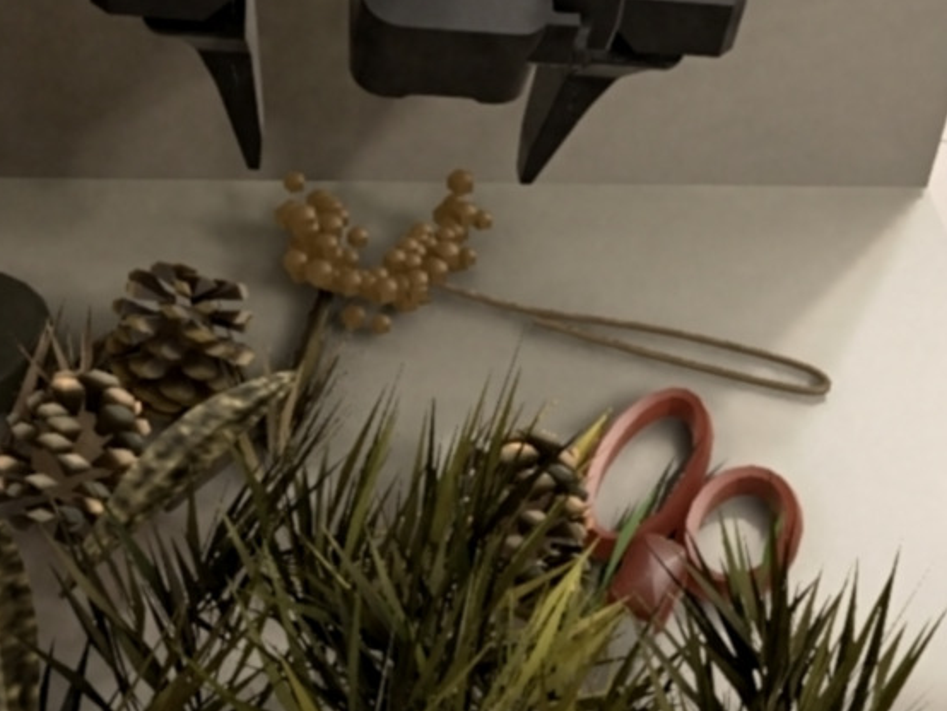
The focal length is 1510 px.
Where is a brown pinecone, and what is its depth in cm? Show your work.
Location: (164, 359)
Opposite edges: (152, 416), (203, 275)
Span in the image = √((203 − 152)² + (416 − 275)²) = 150 px
True span ≈ 4.8 cm
Depth = focal length × true span / span in the image = 1510 × 4.8 / 150 = 48.3 cm
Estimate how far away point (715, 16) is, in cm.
43.7
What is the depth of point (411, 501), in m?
0.37
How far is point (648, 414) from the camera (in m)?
0.49
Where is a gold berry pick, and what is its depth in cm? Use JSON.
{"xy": [411, 279], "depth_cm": 51.8}
